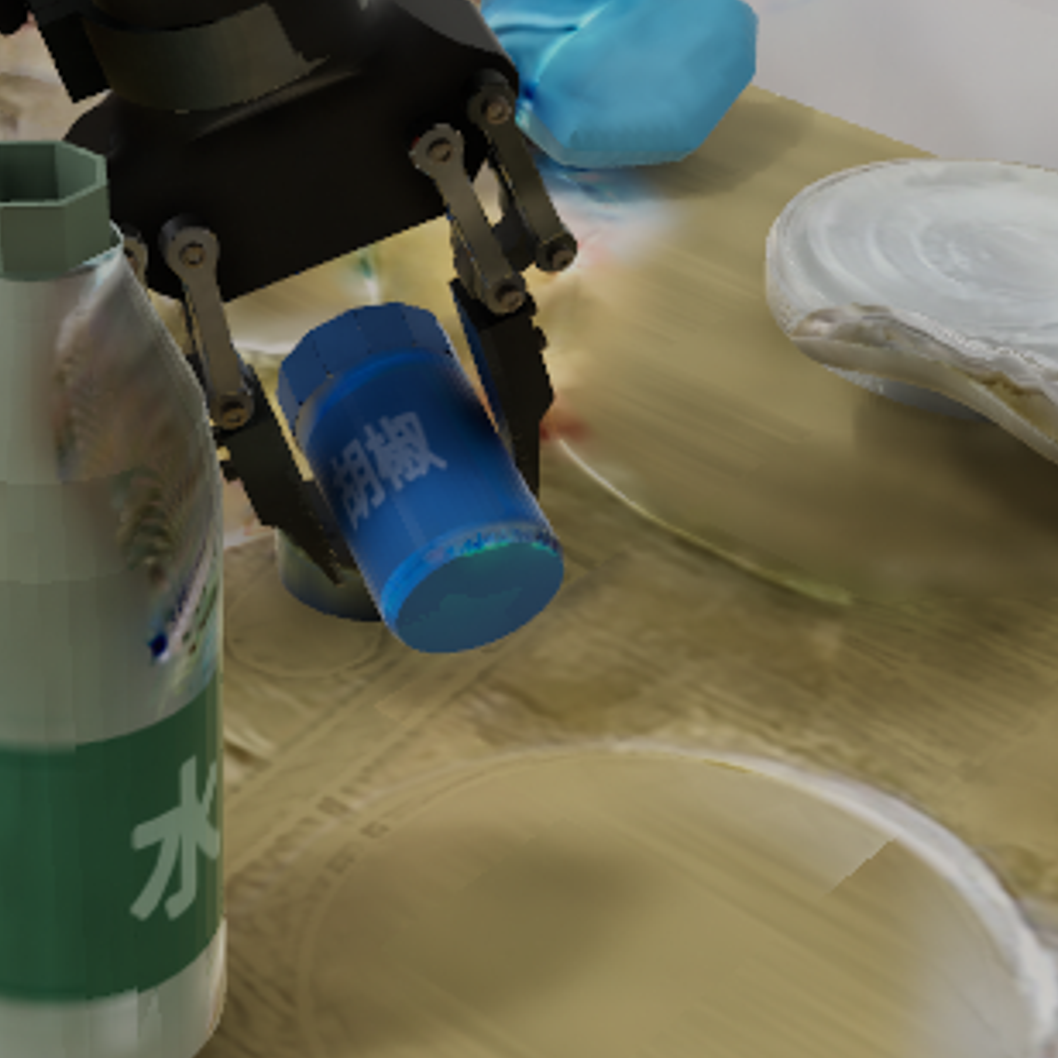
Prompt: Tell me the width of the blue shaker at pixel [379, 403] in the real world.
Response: 41 mm

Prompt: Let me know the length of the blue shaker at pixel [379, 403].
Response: 81 mm

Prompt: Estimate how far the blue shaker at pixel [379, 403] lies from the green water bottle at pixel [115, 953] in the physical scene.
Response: 154 mm

